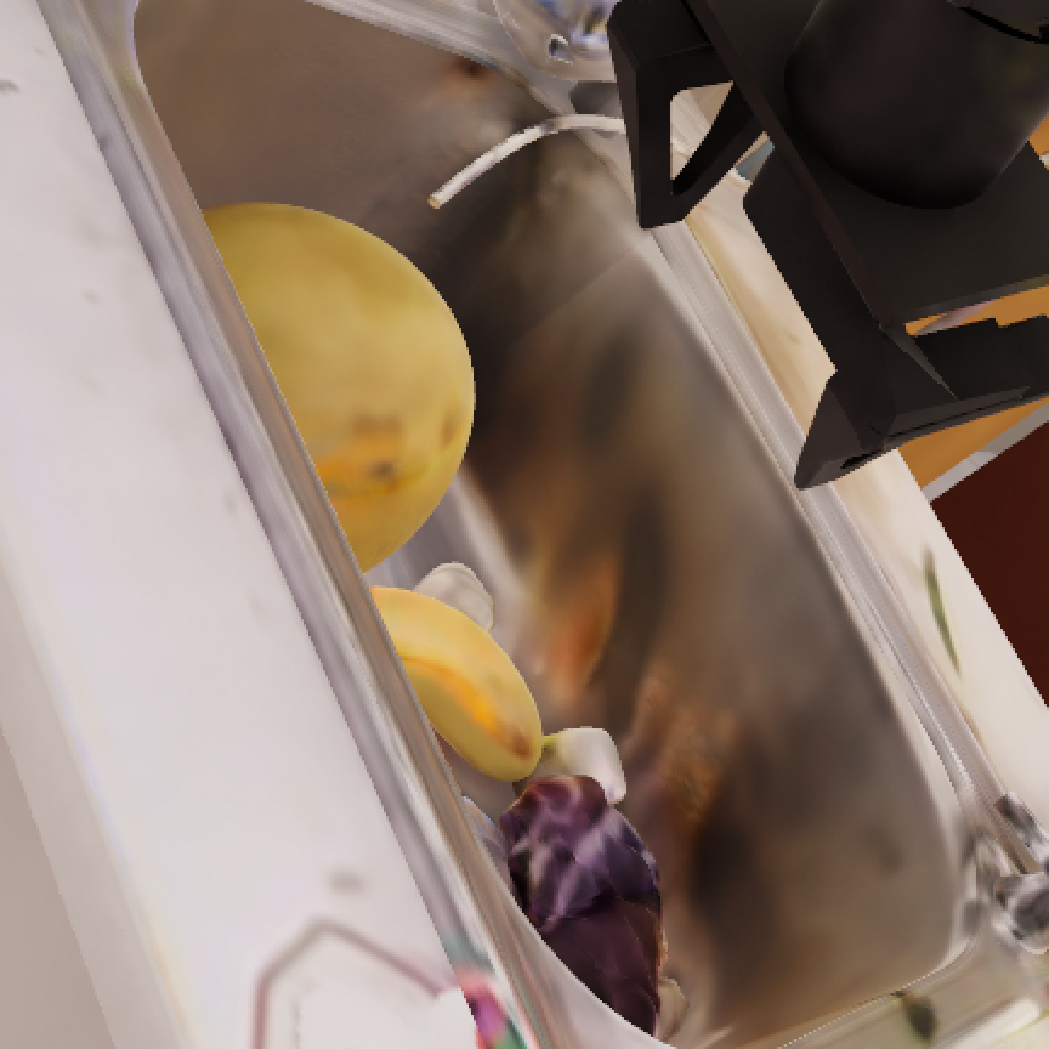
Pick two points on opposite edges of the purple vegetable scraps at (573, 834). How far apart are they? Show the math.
True size ≈ 6.1 cm
Edge pixels: (556, 774), (591, 898)
Apparent size = √((591 - 556)² + (898 - 774)²) = 129 px
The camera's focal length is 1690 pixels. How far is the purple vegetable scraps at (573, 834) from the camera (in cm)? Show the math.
Distance from the camera = focal length · true size / apparent size = 1690 · 6.1 / 129 = 79.9 cm
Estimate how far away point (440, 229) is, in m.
0.87
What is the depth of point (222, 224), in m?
0.69
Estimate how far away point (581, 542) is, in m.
0.85
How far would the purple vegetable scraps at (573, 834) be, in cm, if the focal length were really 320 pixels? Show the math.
Distance from the camera = focal length · true size / apparent size = 320 · 6.1 / 129 = 15.1 cm
